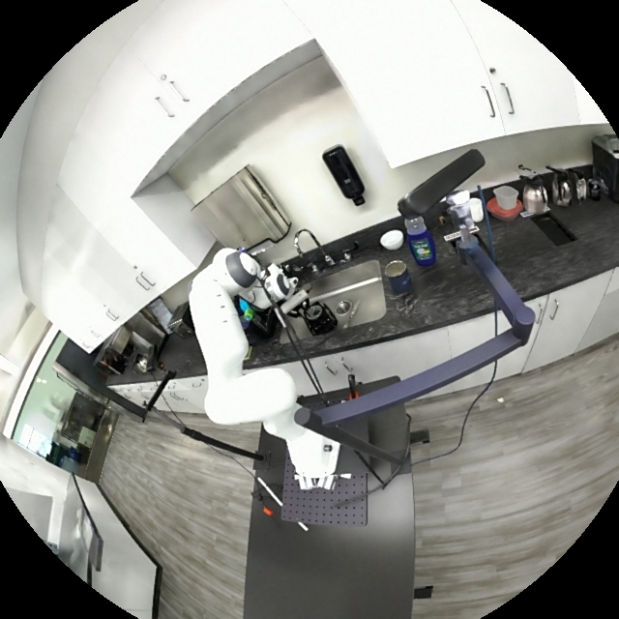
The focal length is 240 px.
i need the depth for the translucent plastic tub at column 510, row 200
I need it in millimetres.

745 mm.

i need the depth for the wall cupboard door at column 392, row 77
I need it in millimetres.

435 mm.

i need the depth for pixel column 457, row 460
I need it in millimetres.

1026 mm.

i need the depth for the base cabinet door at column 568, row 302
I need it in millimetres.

581 mm.

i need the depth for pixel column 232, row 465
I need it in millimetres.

1791 mm.

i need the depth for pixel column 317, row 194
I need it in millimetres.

1084 mm.

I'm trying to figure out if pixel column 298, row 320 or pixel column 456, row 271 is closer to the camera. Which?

Pixel column 456, row 271.

